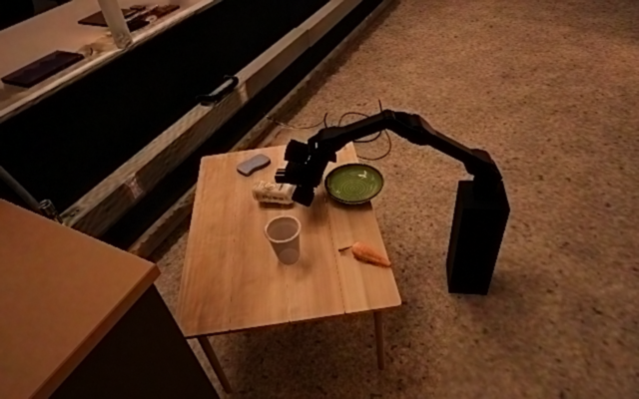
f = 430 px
<question>In this photo, does the green round dish at x=366, y=177 lie less than 79 centimeters from the point the shot was taken from? Return a boolean.</question>
<answer>False</answer>
<question>Estimate the depth separation of the blue sponge at x=257, y=163 relative to the orange toy carrot at x=358, y=250. A rough figure will do.</question>
<answer>The depth gap between the orange toy carrot at x=358, y=250 and the farther blue sponge at x=257, y=163 is 38 centimeters.</answer>
<question>Can you measure the blue sponge at x=257, y=163 to the green round dish at x=366, y=177? A rough figure will do.</question>
<answer>The vector from the blue sponge at x=257, y=163 to the green round dish at x=366, y=177 has a length of 42 centimeters.</answer>
<question>Depth of the spot at x=199, y=256 from the viewer? A rough figure will do.</question>
<answer>The image puts the spot at x=199, y=256 at a depth of 132 centimeters.</answer>
